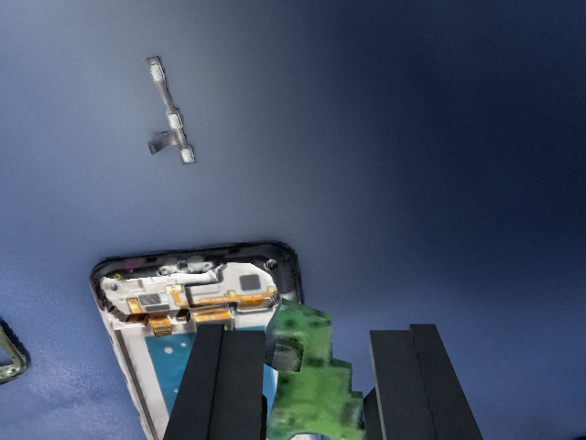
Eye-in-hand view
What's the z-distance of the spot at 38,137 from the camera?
roughly 7.4in
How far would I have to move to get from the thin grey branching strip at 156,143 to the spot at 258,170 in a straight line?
roughly 1.3in
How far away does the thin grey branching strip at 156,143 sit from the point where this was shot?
roughly 7.3in
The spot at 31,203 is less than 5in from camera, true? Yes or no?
no
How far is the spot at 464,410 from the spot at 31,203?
roughly 6.2in
